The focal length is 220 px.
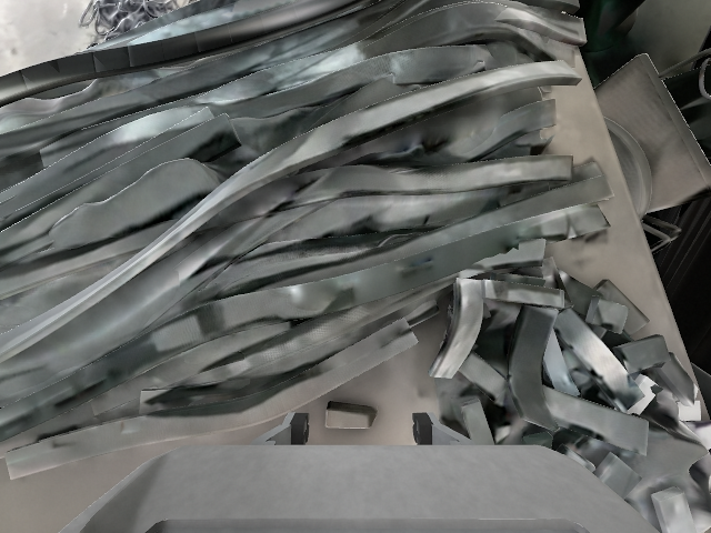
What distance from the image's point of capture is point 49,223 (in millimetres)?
202

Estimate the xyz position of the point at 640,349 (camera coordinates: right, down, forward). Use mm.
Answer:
(311, 90, 241)

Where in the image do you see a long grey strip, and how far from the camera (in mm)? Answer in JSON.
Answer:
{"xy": [64, 398], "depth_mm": 216}

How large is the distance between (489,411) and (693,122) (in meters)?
0.775

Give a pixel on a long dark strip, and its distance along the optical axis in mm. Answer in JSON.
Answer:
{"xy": [277, 19], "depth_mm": 229}

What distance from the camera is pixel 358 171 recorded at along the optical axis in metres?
0.211

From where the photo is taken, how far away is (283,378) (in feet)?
0.817

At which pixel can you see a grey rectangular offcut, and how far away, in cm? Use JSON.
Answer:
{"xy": [526, 294], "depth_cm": 21.9}

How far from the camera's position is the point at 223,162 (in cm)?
21.8

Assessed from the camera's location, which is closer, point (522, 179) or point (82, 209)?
point (82, 209)

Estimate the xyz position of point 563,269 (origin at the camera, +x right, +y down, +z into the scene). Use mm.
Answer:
(255, 3, 270)

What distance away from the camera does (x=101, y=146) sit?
219mm

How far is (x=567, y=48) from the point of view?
275 millimetres

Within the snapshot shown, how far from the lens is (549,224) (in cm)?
22.4

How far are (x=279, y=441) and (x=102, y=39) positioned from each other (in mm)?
1806

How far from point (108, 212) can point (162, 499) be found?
0.229m

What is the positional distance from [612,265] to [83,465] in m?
0.679

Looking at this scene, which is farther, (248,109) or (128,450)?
(128,450)

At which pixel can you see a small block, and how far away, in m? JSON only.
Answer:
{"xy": [350, 416], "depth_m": 0.249}

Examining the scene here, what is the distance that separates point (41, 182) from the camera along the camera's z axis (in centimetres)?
22.0

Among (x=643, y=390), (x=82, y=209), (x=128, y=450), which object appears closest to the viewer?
(x=82, y=209)
